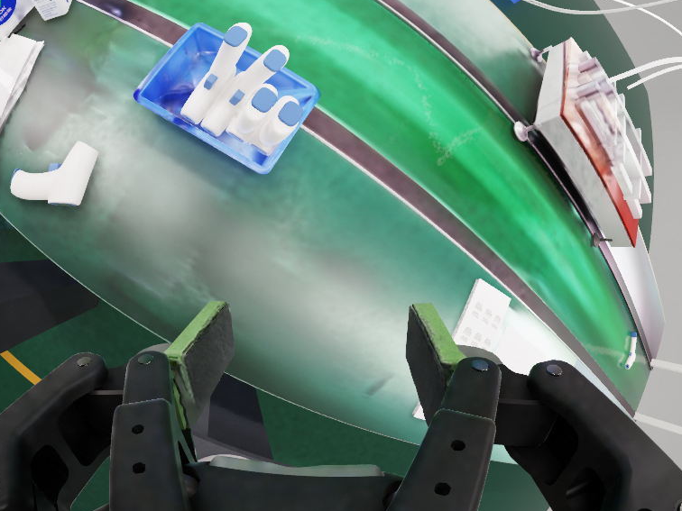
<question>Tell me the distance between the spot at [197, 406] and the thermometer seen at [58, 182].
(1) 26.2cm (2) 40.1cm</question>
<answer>2</answer>
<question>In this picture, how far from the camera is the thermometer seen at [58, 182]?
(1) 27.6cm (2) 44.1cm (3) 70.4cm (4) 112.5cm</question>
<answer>1</answer>
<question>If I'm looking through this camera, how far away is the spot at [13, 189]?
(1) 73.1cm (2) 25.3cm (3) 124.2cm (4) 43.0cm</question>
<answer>2</answer>
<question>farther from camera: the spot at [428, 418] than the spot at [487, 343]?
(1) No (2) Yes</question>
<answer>1</answer>
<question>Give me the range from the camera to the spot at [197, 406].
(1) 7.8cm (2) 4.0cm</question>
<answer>1</answer>
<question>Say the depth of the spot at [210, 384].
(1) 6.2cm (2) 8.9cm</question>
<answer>2</answer>
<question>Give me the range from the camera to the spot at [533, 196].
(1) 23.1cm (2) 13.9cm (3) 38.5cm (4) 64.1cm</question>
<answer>4</answer>
